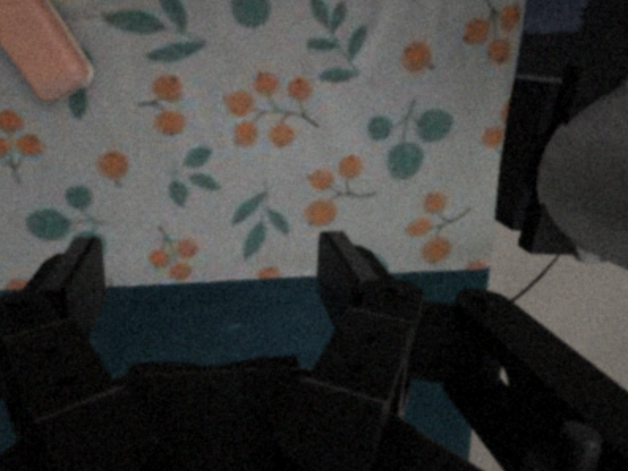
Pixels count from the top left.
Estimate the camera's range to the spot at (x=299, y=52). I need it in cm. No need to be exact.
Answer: 39 centimetres.
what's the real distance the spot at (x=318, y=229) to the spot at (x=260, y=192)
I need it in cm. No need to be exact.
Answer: 7 centimetres.
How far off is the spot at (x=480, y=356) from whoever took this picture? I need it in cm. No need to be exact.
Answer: 11 centimetres.
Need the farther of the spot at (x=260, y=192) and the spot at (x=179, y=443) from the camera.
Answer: The spot at (x=260, y=192).
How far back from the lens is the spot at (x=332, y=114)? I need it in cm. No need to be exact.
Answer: 42 centimetres.
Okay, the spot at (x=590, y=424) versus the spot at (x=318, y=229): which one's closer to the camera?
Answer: The spot at (x=590, y=424).
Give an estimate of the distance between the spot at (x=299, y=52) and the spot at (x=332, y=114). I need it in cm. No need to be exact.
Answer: 6 centimetres.
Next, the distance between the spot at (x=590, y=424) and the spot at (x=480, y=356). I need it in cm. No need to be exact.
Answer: 3 centimetres.
